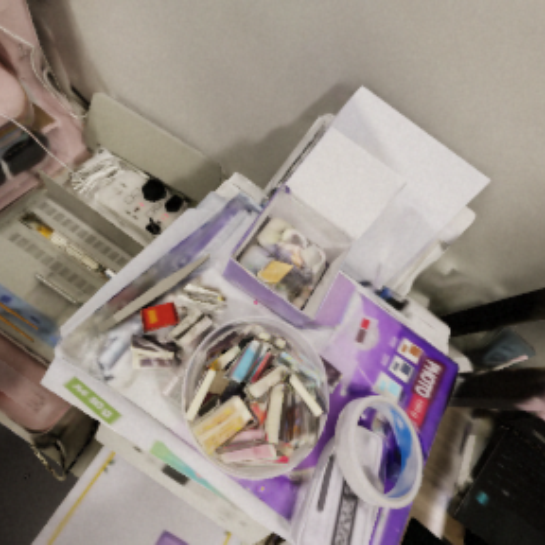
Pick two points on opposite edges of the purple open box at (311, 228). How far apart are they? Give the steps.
Actual span ≈ 20.0 cm
Edge pixels: (261, 302), (365, 149)
Span in pixels = √((365 − 261)² + (302 − 149)²) = 185 px
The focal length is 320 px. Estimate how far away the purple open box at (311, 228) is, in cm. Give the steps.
Distance = focal length × actual span / span in pixels = 320 × 20.0 / 185 = 34.6 cm
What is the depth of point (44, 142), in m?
0.620
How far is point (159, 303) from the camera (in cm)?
30.3
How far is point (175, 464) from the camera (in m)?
0.269
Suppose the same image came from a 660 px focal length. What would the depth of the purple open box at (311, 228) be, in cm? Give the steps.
Distance = focal length × actual span / span in pixels = 660 × 20.0 / 185 = 71.4 cm
